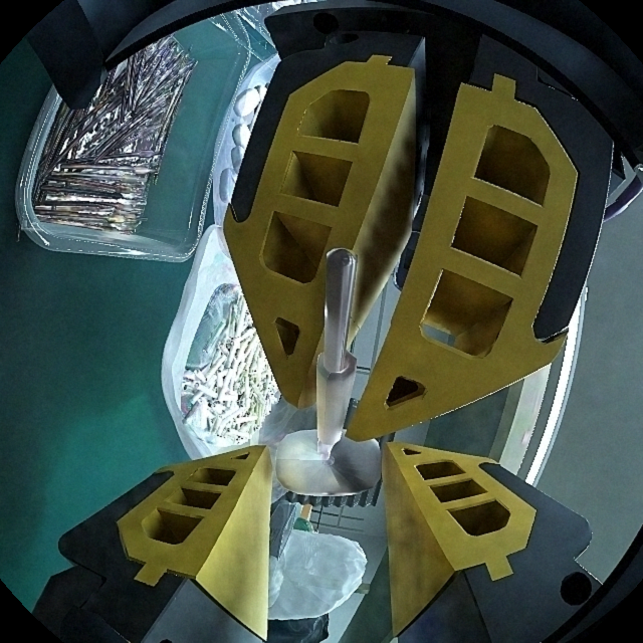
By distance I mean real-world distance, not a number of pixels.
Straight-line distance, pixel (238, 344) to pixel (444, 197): 25.5 cm.
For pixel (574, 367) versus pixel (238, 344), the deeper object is pixel (574, 367).
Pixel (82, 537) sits 2.5 cm from the camera.
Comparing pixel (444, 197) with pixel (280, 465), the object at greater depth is pixel (280, 465).
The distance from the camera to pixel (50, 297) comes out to 9.5 cm.
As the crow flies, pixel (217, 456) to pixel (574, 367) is 127.6 cm.
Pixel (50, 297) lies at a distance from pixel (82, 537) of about 12.8 cm.
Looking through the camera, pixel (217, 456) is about 7.2 cm away.
